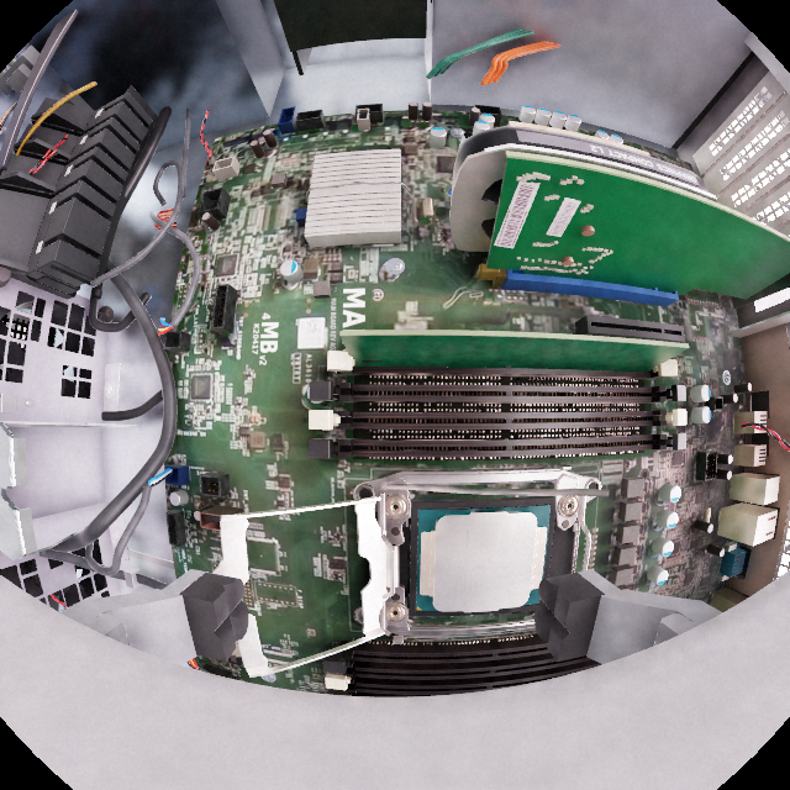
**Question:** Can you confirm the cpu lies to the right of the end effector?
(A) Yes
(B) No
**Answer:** (A)

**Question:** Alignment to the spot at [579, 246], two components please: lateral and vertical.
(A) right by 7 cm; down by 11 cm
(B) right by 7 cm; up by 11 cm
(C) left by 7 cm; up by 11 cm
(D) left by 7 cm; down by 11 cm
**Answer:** (B)

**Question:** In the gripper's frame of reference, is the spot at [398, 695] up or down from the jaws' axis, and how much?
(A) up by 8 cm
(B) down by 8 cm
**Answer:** (B)

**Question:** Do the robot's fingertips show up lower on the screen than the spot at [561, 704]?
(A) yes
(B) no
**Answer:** (B)

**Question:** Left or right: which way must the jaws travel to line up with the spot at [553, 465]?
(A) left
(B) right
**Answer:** (B)

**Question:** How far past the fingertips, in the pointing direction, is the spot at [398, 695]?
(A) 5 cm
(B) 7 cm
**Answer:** (A)

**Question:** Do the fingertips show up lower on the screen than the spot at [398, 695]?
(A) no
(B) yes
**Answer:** (A)

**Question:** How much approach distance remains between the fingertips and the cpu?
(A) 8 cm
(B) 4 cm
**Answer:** (B)

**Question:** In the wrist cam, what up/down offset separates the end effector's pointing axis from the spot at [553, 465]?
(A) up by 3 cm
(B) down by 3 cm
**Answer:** (A)

